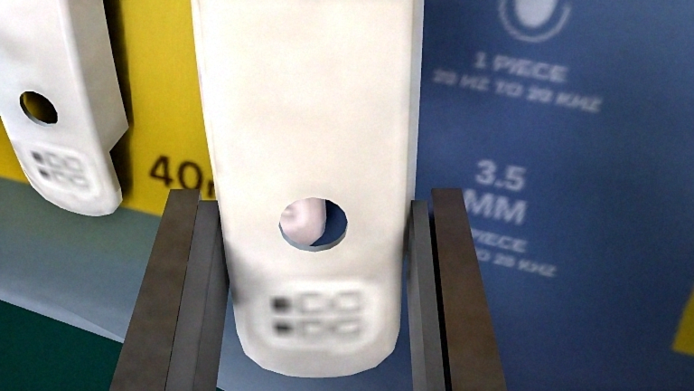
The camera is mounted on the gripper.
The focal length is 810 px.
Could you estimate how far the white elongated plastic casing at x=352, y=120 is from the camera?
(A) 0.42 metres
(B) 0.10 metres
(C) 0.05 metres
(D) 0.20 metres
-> B
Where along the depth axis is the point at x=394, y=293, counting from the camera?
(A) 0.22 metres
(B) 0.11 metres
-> B
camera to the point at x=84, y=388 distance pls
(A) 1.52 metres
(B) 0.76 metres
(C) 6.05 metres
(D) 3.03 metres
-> A
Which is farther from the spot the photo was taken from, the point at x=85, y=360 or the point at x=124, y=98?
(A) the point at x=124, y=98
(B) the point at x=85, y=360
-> B
